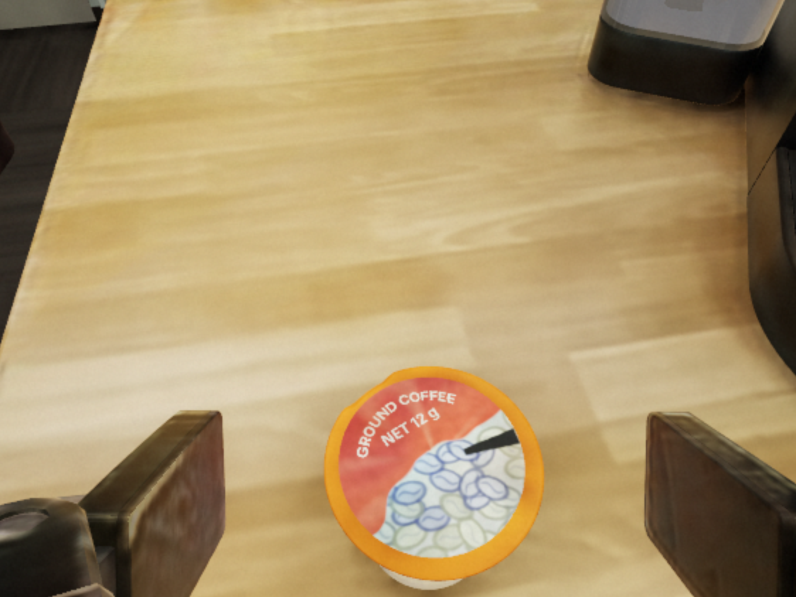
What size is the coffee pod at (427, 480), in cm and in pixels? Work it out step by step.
Real span ≈ 5.0 cm
Endpoints: (349, 538), (522, 411)
Span in the image = √((522 − 349)² + (538 − 411)²) = 215 px
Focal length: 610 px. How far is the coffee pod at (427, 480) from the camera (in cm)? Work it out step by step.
Depth = focal length × real span ÷ span in the image = 610 × 5.0 ÷ 215 = 14.2 cm
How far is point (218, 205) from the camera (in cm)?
26.2
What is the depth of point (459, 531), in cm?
13.1
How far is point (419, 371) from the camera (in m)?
0.158
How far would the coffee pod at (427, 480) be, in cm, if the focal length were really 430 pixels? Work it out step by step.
Depth = focal length × real span ÷ span in the image = 430 × 5.0 ÷ 215 = 10.0 cm
